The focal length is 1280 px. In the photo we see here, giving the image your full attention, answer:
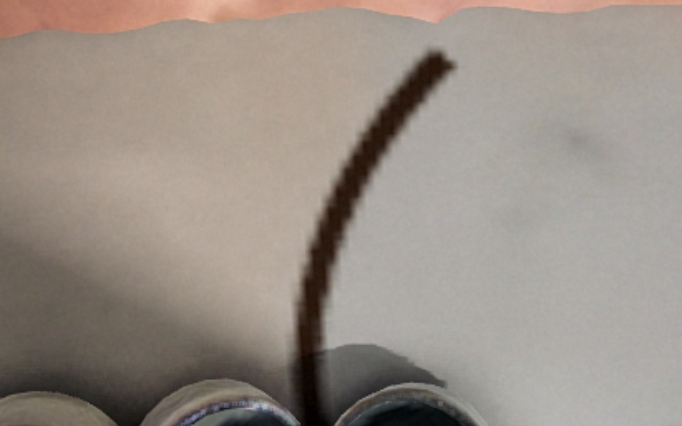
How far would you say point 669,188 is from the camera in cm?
11.6

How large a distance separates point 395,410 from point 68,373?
3.2 cm

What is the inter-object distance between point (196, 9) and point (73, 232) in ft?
0.084

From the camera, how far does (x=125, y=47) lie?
4.39 inches

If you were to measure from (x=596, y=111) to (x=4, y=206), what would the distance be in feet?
0.177

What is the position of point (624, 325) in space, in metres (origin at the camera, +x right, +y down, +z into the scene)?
(0.027, 0.011, 0.123)

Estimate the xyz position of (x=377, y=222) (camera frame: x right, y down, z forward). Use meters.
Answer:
(0.003, 0.001, 0.119)

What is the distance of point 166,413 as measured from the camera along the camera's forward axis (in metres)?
0.119

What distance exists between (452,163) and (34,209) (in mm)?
38

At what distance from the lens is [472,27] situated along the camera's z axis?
110 millimetres

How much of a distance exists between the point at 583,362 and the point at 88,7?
0.188 feet

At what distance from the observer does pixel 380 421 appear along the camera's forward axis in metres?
0.120

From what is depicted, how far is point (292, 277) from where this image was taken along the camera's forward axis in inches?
4.78

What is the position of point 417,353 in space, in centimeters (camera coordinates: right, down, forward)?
(0.7, 1.4, 12.5)

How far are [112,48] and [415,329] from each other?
3.9 centimetres

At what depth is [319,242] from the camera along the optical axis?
0.393ft

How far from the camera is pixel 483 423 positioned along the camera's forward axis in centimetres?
12.2

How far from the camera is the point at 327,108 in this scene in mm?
113
